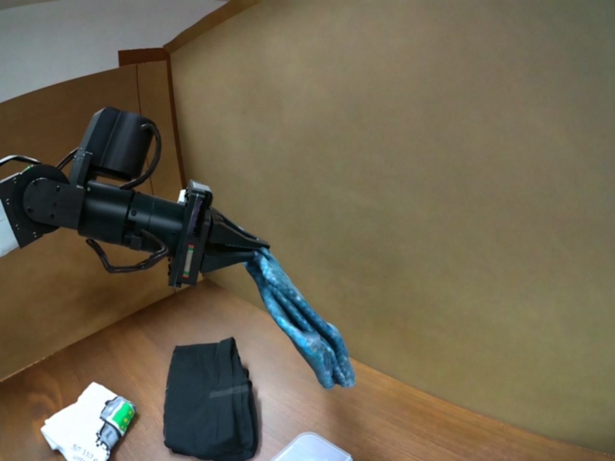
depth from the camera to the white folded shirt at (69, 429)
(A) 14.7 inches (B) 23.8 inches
A

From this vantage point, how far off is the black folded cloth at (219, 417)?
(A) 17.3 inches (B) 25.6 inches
A

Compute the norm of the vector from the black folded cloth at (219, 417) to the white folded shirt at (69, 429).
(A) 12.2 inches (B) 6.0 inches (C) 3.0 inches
A

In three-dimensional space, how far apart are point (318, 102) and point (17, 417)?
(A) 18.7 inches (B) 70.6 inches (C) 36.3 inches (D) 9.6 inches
C

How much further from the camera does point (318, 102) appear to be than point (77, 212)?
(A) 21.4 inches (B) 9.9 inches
B

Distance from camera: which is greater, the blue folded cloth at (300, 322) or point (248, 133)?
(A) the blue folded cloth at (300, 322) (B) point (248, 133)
B

